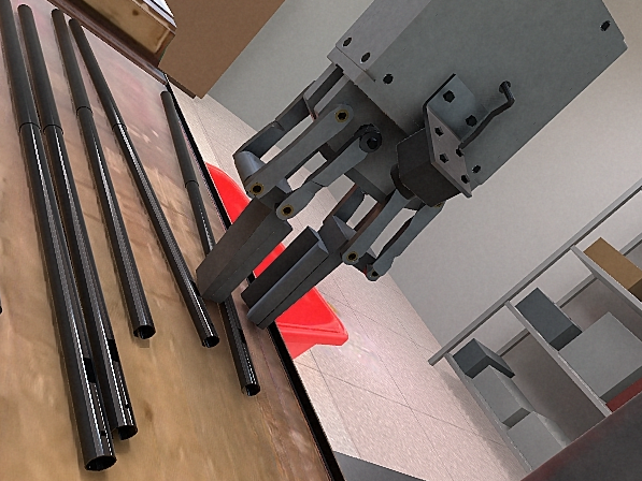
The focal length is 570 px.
[INFO] distance to the thin black tube at (194, 191) minus distance to the surface at (372, 41): 13.5 centimeters.
[INFO] extra depth of the surface at (569, 71) over the surface at (218, 470): 6.2 centimeters.
[INFO] larger camera distance the surface at (29, 188) or the surface at (290, 173): The surface at (290, 173).
[INFO] the surface at (283, 472) z distance from camera: 23.0 centimeters.
[INFO] the surface at (359, 185) distance to camera: 27.4 centimeters.
[INFO] est. distance the surface at (372, 41) to the thin black tube at (194, 191): 17.9 centimeters.
